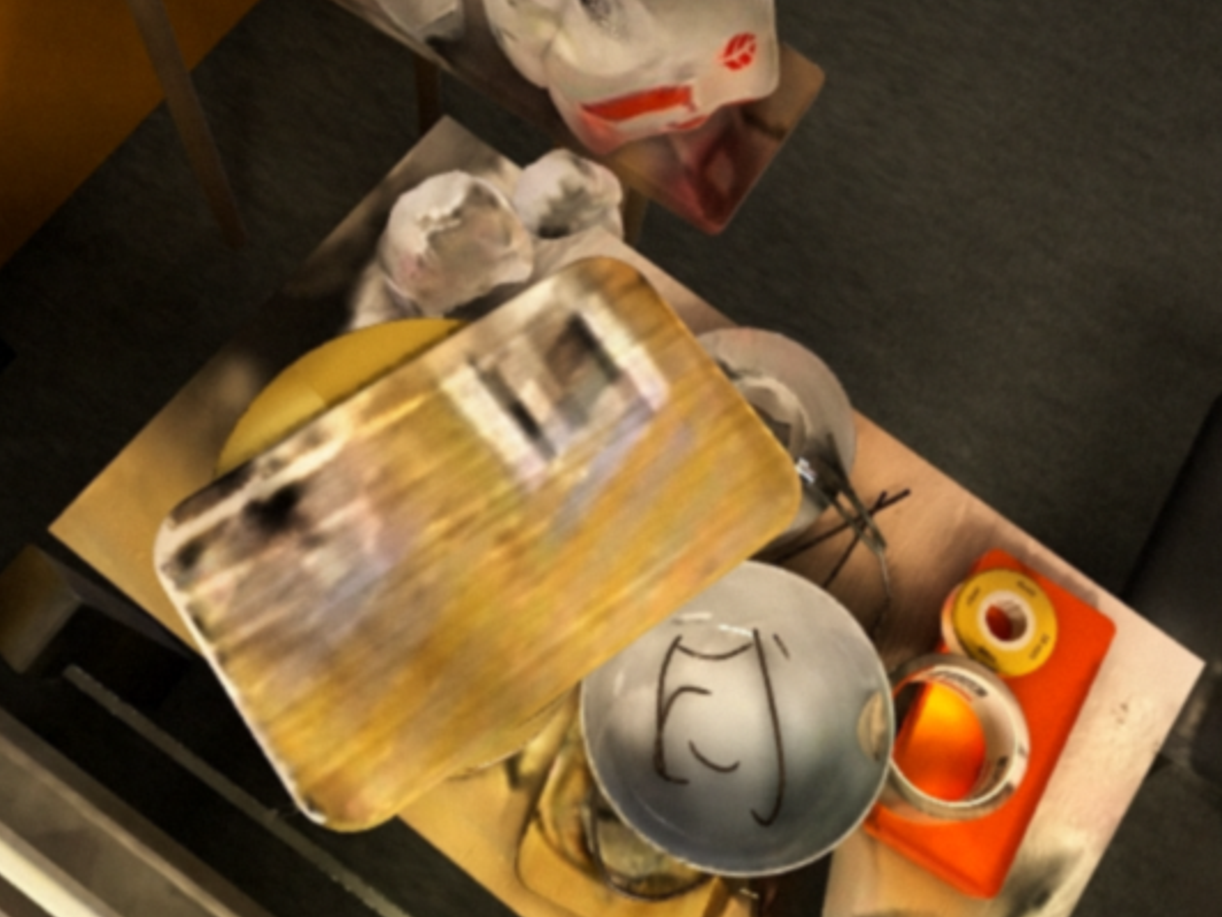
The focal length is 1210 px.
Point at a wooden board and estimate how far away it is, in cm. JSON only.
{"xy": [389, 515], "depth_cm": 49.1}
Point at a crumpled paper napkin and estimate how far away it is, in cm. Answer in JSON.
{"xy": [437, 233], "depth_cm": 79.4}
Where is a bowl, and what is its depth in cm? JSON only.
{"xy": [832, 667], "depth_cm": 74.7}
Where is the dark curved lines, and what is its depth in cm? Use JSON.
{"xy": [658, 741], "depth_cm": 73.3}
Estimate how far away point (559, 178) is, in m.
0.86
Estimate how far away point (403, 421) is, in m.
0.51
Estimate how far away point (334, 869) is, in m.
1.20
